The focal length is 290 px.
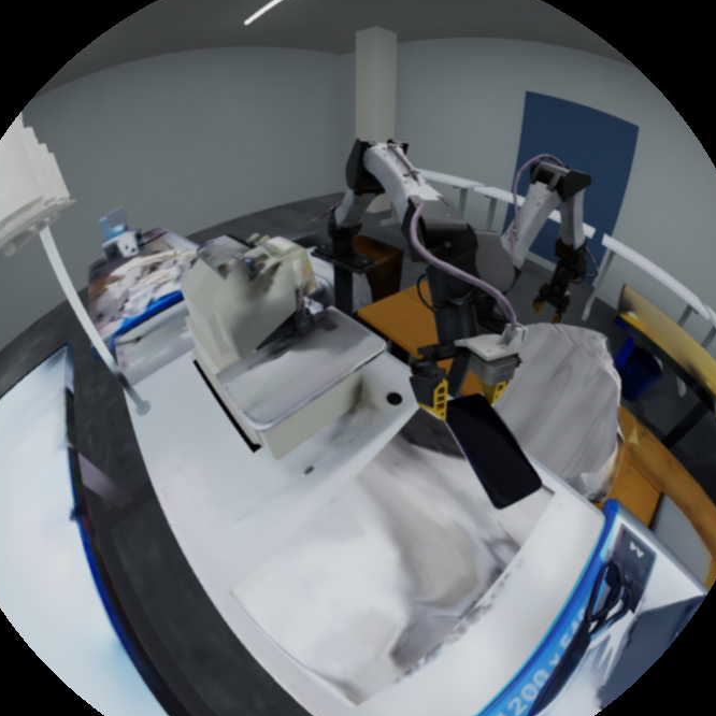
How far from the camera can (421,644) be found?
209 millimetres

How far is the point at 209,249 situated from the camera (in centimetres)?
41.5

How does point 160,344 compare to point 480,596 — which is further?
point 160,344

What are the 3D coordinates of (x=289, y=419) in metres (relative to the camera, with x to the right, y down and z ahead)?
(-0.087, 0.078, 0.355)

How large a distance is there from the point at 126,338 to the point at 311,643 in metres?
0.778

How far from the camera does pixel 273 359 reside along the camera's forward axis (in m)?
0.395

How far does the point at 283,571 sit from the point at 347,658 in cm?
13.6

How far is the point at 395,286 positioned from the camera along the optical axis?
60.21 inches

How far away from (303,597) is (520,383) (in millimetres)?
738

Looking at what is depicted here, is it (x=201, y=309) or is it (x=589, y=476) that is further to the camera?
(x=589, y=476)

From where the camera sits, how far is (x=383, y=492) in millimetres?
359

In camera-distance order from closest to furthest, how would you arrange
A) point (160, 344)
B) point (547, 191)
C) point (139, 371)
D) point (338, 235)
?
point (547, 191), point (139, 371), point (160, 344), point (338, 235)

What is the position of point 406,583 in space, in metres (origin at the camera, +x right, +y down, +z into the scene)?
(0.061, 0.267, 0.269)

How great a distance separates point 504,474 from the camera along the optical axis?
11.87 inches

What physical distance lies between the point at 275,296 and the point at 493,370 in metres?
0.268

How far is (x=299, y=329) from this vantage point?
1.385 ft

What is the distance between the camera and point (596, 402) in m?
0.686
